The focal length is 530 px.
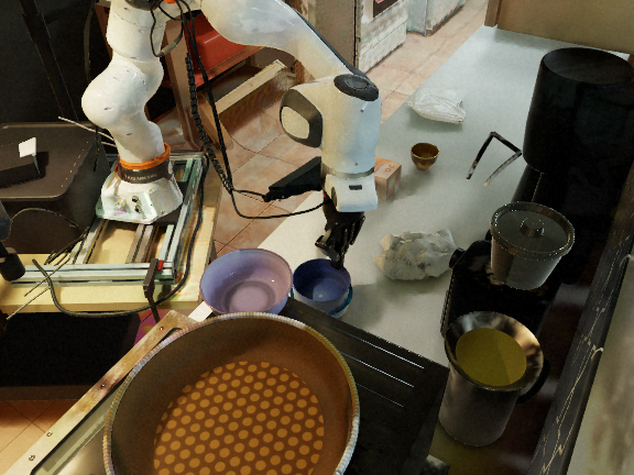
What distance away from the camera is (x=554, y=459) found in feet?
1.816

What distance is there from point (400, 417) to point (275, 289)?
0.233 meters

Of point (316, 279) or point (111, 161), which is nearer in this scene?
point (316, 279)

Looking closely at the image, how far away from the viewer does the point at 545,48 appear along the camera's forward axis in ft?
6.062

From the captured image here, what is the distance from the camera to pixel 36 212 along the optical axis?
4.215ft

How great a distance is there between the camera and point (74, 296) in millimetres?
1271

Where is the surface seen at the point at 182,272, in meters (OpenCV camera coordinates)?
(-0.336, 0.086, 1.323)

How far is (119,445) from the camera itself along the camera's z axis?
1.713 feet

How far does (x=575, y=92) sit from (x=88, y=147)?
1.148 meters

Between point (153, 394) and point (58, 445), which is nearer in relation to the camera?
point (153, 394)

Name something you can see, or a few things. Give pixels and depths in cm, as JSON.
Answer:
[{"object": "white bag", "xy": [443, 103], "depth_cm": 150.7}, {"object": "purple bowl", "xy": [270, 275], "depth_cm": 71.7}, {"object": "black coffee machine", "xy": [561, 172], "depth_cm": 89.0}]

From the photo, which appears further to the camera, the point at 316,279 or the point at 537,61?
the point at 537,61

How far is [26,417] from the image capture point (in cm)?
188.9

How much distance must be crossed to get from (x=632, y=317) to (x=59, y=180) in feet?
4.019

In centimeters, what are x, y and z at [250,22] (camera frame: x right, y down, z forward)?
(-11.0, -35.6, 87.7)

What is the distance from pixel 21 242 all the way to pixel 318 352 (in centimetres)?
107.4

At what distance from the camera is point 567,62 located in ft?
2.740

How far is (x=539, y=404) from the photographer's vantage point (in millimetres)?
854
